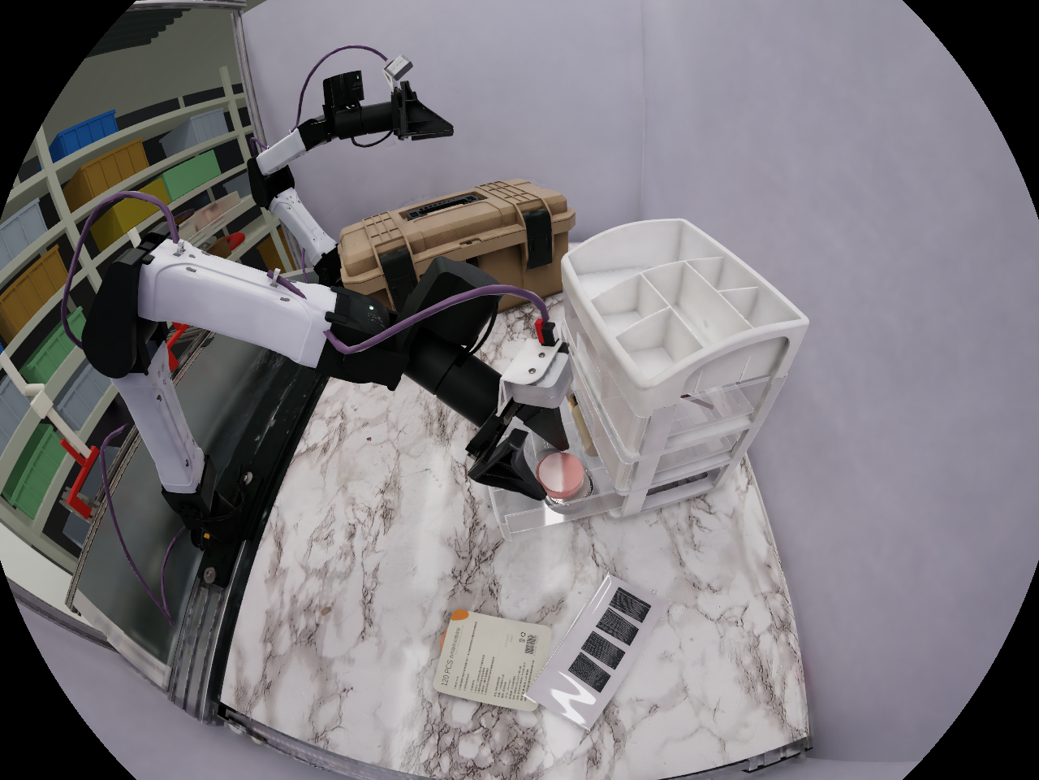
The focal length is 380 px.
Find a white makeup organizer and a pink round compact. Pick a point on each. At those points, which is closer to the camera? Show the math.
White makeup organizer: at (656, 294), depth ≈ 32.6 cm
Pink round compact: at (569, 472), depth ≈ 42.8 cm
Comparison: 32.6 < 42.8
Answer: white makeup organizer
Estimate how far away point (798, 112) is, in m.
0.246
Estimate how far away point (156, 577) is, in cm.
36.8
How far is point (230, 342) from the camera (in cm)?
83.5
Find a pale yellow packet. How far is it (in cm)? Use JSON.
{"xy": [472, 665], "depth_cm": 31.8}
